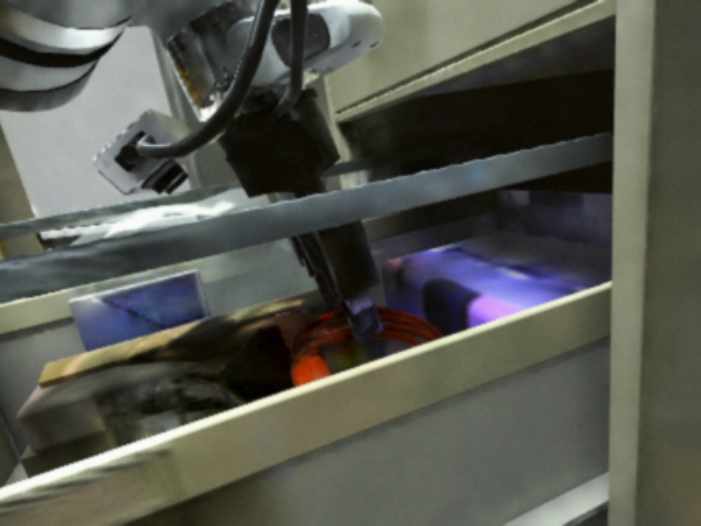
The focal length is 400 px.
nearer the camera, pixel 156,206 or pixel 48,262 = pixel 48,262
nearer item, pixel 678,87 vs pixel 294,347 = pixel 678,87
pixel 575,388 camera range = 0.221 m
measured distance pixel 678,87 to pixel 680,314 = 0.102 m
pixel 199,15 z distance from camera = 0.213 m
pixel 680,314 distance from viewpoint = 0.196 m
